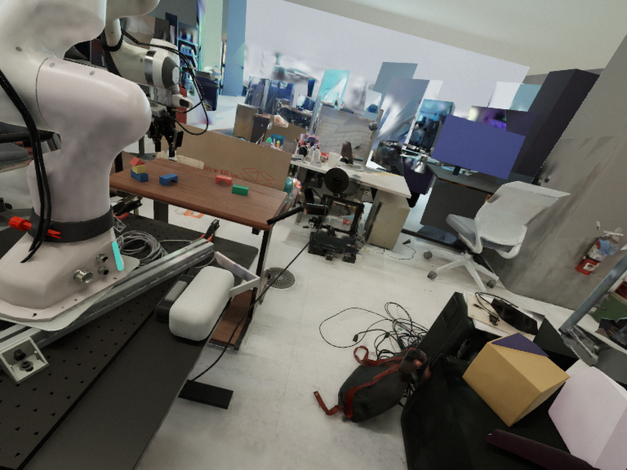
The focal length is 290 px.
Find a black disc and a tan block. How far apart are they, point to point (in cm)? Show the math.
Black disc: pixel (339, 176), depth: about 206.8 cm
Tan block: pixel (521, 366), depth: about 90.1 cm
Difference in the image plane: about 95.2 cm
Depth difference = 206.8 - 90.1 = 116.7 cm
Total distance = sqrt(difference in the image plane^2 + depth difference^2) = sqrt(95.2^2 + 116.7^2) = 150.6 cm
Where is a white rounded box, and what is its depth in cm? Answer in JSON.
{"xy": [200, 305], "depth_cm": 56.0}
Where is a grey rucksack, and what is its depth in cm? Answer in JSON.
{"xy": [366, 397], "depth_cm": 114.3}
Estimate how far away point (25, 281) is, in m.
0.470
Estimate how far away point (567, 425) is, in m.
0.923
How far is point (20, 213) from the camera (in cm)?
165.3
